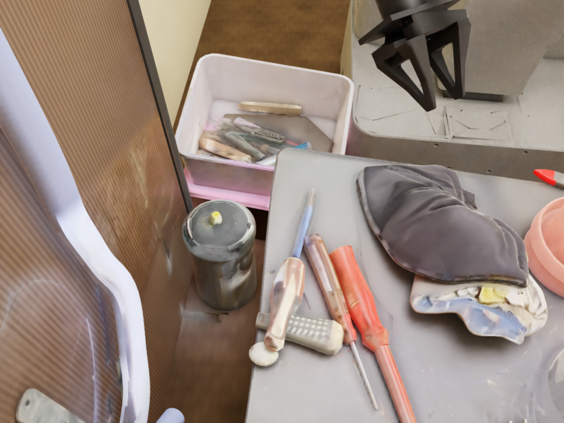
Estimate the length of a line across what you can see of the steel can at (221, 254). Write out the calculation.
Real span ≈ 11.6 cm
Edge pixels: (190, 255), (254, 254)
Apparent span = √((254 - 190)² + (255 - 254)²) = 64 px
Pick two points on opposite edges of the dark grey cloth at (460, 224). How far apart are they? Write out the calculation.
Real span ≈ 14.6 cm
Edge pixels: (367, 217), (511, 229)
Apparent span = √((511 - 367)² + (229 - 217)²) = 144 px
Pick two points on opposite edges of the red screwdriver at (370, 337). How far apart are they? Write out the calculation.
Real span ≈ 2.6 cm
Edge pixels: (362, 341), (387, 330)
Apparent span = √((387 - 362)² + (341 - 330)²) = 27 px
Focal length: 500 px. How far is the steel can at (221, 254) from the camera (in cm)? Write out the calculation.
Depth = focal length · real span / apparent span = 500 · 11.6 / 64 = 90.6 cm
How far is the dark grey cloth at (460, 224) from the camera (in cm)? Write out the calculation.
Depth = focal length · real span / apparent span = 500 · 14.6 / 144 = 50.7 cm
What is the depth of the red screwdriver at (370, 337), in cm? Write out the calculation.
Depth = focal length · real span / apparent span = 500 · 2.6 / 27 = 48.1 cm
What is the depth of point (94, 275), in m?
0.50
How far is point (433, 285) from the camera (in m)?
0.48
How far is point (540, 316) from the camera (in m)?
0.47
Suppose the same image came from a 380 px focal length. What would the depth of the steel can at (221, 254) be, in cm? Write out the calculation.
Depth = focal length · real span / apparent span = 380 · 11.6 / 64 = 68.9 cm
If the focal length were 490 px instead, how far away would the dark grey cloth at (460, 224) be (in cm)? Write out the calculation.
Depth = focal length · real span / apparent span = 490 · 14.6 / 144 = 49.7 cm
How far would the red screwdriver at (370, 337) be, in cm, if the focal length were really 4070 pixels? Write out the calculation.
Depth = focal length · real span / apparent span = 4070 · 2.6 / 27 = 391.9 cm
